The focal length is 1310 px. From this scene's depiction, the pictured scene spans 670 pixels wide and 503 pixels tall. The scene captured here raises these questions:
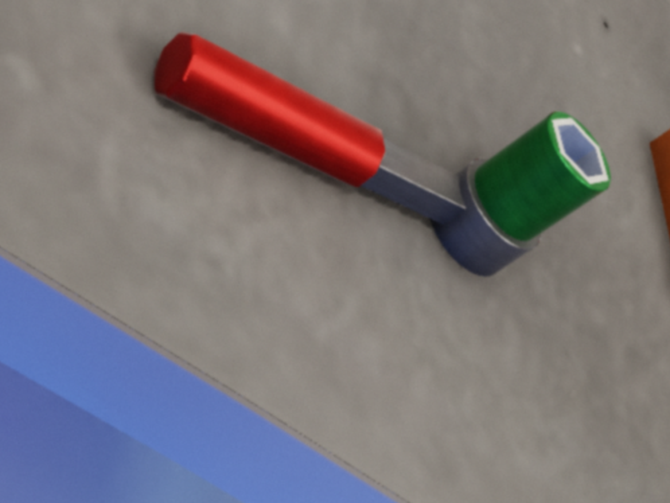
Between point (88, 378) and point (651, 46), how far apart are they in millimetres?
313

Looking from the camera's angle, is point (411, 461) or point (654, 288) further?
point (654, 288)

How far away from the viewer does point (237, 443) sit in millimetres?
250

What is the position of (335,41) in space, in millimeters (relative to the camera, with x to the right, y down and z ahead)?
(0, -53, 332)

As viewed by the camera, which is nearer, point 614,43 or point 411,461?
point 411,461

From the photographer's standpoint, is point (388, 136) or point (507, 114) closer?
point (388, 136)

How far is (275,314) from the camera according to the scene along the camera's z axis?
26.1cm

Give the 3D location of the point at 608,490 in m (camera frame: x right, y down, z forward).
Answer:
(0.065, 0.057, 0.312)

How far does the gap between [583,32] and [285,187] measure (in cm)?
19.9

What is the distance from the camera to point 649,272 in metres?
0.39

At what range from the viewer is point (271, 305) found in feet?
0.86

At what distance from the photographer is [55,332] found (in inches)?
9.19

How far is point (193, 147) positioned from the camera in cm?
27.1

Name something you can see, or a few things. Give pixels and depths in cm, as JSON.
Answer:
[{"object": "ratchet", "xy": [298, 123], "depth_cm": 27.9}, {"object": "socket", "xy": [554, 180], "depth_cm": 29.8}]

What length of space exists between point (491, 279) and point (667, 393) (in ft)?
0.23

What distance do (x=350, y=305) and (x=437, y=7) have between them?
13.4 cm

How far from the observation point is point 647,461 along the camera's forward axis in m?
0.33

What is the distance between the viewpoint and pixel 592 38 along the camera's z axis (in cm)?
45.2
